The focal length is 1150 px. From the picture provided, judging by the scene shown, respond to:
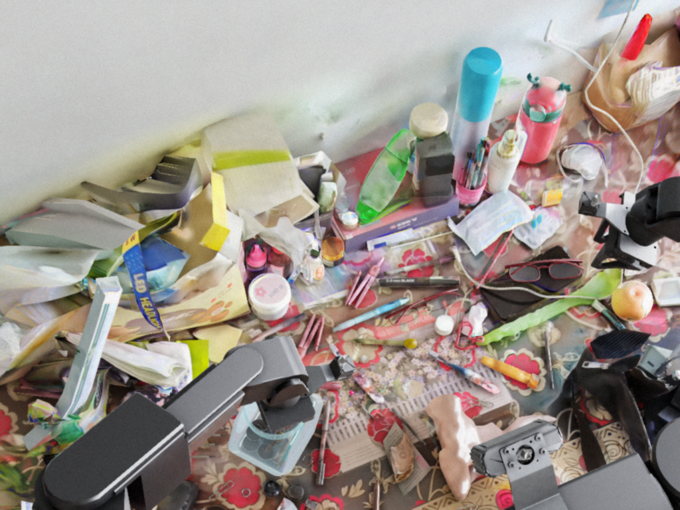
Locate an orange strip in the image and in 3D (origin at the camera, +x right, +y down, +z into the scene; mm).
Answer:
(493, 362), at (250, 176, 1874)

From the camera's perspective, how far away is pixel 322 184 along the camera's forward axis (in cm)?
185.0

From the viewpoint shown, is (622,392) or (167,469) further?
(622,392)

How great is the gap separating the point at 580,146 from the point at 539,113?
159 mm

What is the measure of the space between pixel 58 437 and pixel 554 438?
858mm

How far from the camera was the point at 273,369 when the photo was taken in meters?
1.451

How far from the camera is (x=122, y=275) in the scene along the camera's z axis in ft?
5.599

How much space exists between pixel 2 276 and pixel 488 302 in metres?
0.785

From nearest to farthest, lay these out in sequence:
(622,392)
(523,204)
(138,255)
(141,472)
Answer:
(141,472), (138,255), (622,392), (523,204)

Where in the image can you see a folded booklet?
(127,366)

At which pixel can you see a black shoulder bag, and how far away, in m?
[596,376], 1.812 m

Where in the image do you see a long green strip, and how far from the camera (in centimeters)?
(539, 314), 192.0 centimeters

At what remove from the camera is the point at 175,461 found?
4.399 feet

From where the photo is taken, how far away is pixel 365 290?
193.1 centimetres

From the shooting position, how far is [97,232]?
1.653 meters

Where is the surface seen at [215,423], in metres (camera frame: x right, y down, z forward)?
(-0.151, 0.205, 1.400)

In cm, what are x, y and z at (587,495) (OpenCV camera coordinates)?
(26.3, 25.5, 122.4)

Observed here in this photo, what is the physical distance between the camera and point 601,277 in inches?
77.12

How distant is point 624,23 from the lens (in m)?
1.911

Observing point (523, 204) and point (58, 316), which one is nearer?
point (58, 316)

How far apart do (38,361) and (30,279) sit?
0.684 feet
